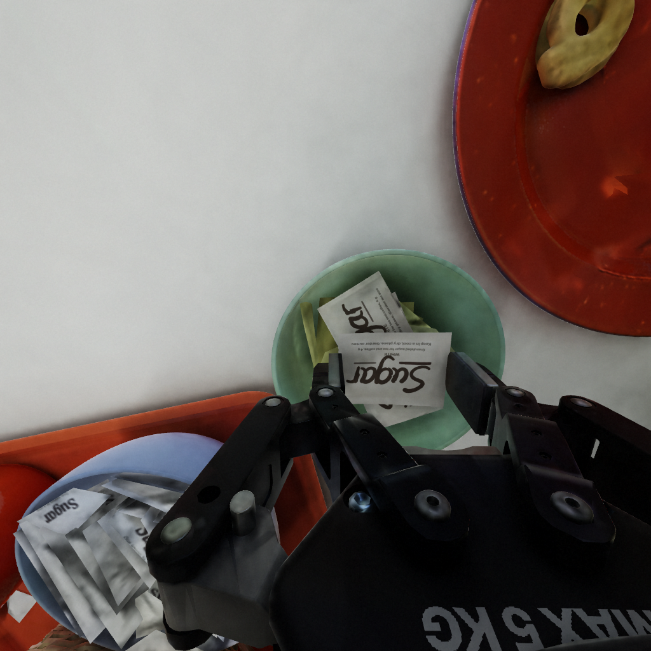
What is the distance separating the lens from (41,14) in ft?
0.53

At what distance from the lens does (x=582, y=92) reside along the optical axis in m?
0.17

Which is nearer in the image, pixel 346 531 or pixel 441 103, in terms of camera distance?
pixel 346 531

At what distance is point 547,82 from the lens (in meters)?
0.15

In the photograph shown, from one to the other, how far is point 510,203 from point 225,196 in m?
0.17

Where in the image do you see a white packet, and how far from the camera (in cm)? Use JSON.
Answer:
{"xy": [400, 373], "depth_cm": 15.6}

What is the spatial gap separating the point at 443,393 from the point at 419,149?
0.454 ft

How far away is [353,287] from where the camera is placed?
16.8 centimetres

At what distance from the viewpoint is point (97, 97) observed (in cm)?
17.3

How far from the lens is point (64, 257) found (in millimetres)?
199

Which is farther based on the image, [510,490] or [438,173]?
[438,173]

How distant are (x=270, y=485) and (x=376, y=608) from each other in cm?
4.9

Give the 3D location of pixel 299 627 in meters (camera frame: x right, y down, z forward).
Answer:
(-0.004, 0.046, 0.047)

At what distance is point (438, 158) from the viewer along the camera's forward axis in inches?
7.10

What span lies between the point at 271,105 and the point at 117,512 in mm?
231

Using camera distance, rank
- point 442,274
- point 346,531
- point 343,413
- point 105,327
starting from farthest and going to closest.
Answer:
point 105,327, point 442,274, point 343,413, point 346,531

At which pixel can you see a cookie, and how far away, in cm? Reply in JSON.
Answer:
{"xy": [558, 68], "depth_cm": 14.9}

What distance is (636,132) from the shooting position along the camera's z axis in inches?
6.81

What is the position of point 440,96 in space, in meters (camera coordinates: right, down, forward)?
(0.063, -0.127, 0.171)
